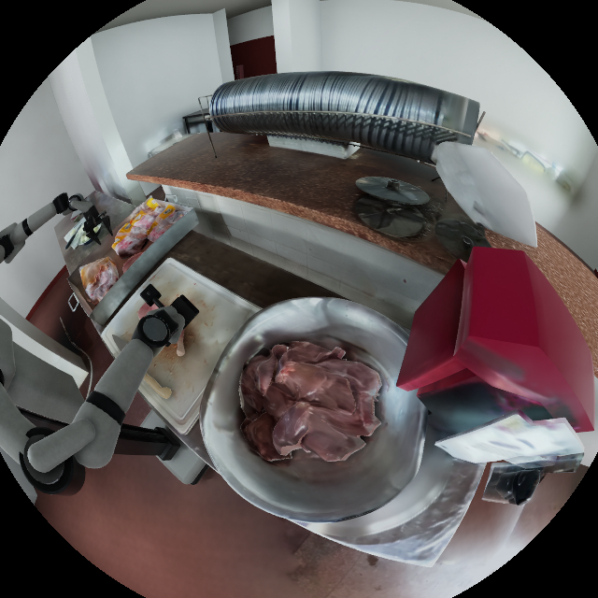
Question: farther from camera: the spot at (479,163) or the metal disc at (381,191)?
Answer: the metal disc at (381,191)

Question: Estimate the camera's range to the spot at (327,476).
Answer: approximately 396 millimetres

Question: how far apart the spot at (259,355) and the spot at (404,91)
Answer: approximately 706 millimetres

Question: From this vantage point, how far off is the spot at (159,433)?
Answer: approximately 930 millimetres

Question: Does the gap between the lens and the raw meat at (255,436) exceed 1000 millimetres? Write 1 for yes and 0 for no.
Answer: 0

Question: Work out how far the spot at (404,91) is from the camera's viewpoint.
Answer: approximately 326 millimetres

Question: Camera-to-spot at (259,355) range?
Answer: approximately 529 millimetres

